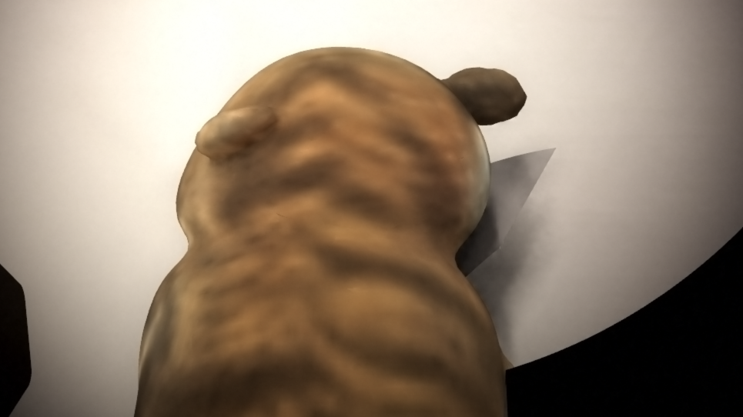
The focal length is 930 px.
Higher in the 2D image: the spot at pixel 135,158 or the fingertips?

The spot at pixel 135,158 is higher in the 2D image.

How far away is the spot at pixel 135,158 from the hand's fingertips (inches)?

The gap is 5.1 in.

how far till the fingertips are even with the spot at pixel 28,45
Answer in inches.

The spot at pixel 28,45 is 5.7 in ahead.

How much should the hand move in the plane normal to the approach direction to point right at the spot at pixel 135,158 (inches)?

Move 2.1 in left and 0.6 in down.

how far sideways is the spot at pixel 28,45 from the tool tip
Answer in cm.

That's 8.4 cm left.

